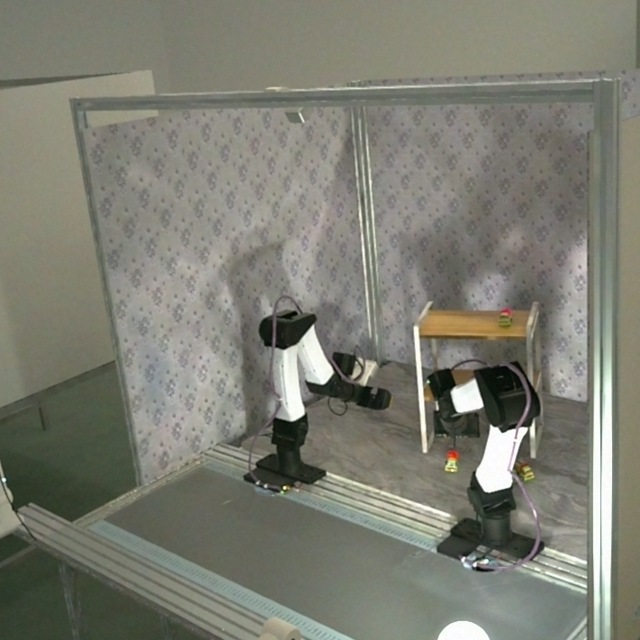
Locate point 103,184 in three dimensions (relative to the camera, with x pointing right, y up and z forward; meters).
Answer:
(-0.518, 0.326, 2.151)

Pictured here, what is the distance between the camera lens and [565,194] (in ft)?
8.072

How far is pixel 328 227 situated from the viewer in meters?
2.795

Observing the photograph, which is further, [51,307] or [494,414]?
[51,307]

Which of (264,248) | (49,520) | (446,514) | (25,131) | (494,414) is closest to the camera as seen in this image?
(494,414)

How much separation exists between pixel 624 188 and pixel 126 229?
1.256 meters

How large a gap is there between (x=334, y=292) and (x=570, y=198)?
0.797 metres

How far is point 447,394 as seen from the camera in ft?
6.472

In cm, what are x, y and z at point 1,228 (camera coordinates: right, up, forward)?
(-106.6, 30.7, 300.7)

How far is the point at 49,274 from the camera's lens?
3175 millimetres

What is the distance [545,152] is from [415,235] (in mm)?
527

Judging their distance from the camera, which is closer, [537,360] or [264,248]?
[537,360]

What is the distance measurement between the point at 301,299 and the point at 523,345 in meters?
0.684

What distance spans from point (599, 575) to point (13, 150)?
233.6 cm

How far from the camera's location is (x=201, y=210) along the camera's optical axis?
2393mm

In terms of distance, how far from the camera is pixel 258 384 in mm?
2659

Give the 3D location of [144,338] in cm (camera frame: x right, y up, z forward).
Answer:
(-45.1, -4.9, 231.1)

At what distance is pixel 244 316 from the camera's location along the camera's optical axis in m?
2.572

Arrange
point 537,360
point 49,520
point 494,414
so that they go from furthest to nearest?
1. point 537,360
2. point 49,520
3. point 494,414

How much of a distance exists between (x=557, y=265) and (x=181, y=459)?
1183 millimetres

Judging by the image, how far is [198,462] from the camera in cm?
246.0

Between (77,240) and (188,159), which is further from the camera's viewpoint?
(77,240)

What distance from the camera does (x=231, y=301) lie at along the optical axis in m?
2.527
